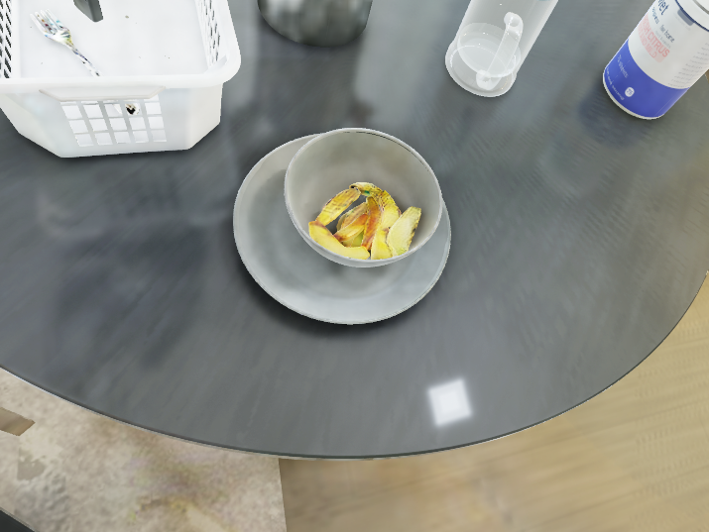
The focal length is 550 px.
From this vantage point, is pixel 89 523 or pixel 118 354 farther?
pixel 89 523

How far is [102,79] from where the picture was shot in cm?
44.0

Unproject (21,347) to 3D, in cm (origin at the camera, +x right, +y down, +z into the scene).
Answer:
(-23.8, 5.7, 47.2)

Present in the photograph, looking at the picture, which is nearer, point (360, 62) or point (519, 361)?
point (519, 361)

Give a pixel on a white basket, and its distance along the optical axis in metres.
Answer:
(46, 99), 0.457 metres

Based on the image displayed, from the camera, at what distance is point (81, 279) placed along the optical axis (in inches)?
19.60

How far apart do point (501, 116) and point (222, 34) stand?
33.2 centimetres

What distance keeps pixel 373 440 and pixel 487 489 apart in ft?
2.794

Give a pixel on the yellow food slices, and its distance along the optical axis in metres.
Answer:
(361, 230), 0.511 metres

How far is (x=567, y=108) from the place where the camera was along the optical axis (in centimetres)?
67.4

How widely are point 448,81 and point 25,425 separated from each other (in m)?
0.602

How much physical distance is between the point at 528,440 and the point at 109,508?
83.1 centimetres

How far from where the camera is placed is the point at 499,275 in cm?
55.7

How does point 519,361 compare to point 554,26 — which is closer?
point 519,361

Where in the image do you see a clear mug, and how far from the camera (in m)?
[500, 16], 0.552 m

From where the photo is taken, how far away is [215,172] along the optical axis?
0.556 metres

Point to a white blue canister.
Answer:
(647, 59)

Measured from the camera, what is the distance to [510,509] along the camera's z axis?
119.7cm

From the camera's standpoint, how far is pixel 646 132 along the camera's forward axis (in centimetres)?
68.2

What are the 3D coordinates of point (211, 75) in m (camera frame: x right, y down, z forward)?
(-0.109, -0.152, 0.457)

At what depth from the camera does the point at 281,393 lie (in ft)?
1.581
